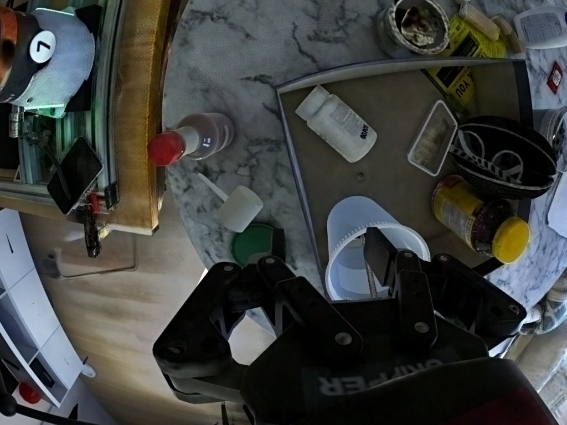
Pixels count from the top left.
Quick one: depth of the phone at pixel <75, 167>?
a. 7.4 inches
b. 4.1 inches
c. 2.2 inches
d. 13.7 inches
-> d.
Calculate the distance from the phone at pixel <75, 167> to the clear plastic tray at pixel <441, 128>.
a. 22.8 inches
b. 11.1 inches
c. 5.5 inches
-> a.
Estimate how far from the lens the white plastic scoop at pixel <237, 214> is.
a. 6.8 inches
b. 27.0 inches
c. 3.4 inches
d. 13.5 inches
-> d.
